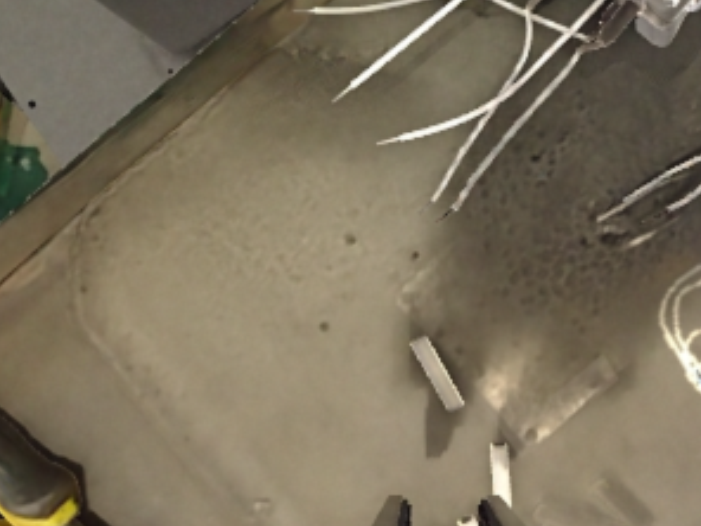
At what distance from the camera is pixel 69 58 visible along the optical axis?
0.757m

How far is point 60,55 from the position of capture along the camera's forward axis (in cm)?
75.9

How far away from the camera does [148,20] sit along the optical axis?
0.629 meters

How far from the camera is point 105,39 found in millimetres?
747

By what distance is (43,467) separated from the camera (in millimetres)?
234

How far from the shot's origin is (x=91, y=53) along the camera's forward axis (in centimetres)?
75.1

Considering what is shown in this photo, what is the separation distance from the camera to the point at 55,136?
764mm
